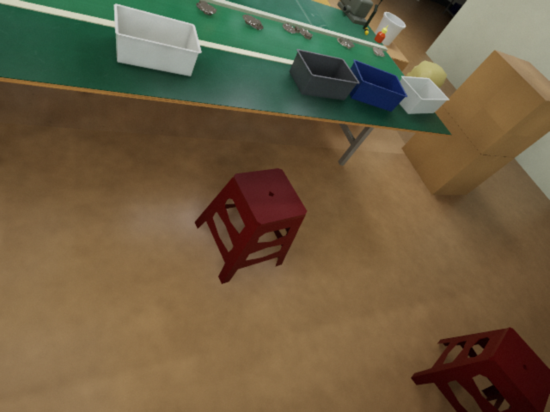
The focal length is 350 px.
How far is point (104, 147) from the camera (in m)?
1.971
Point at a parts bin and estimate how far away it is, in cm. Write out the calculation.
Position in the image: (156, 46)
Edges: (116, 32), (200, 49)
Size in pixels = √((200 - 116)² + (49 - 32)²) = 86 px
Actual size ≈ 34.5 cm
Depth = focal length · actual size / size in pixels = 350 · 34.5 / 86 = 140.4 cm
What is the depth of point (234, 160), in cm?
232.3
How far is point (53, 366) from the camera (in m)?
1.306
